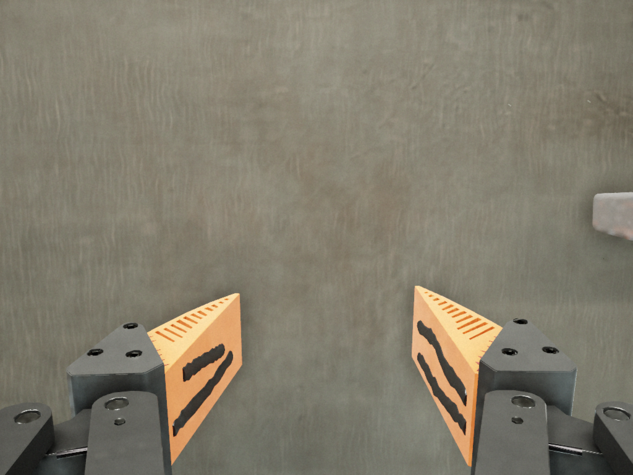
[INFO] point <423, 102> distance from point <373, 167> (inches): 1.1
[INFO] distance point <68, 404> to point <406, 33> (inches): 7.0
[INFO] sensor-to-point <423, 102> distance (inches): 8.4
[INFO] camera depth of point <75, 86> (inches): 8.1
[INFO] distance from camera to point <373, 167> (inches): 8.5
[INFO] depth of point <480, 202> (inches): 8.6
[INFO] distance point <75, 86> to point <23, 361> (inches): 3.9
[INFO] point <406, 33> camera depth (inches): 8.2
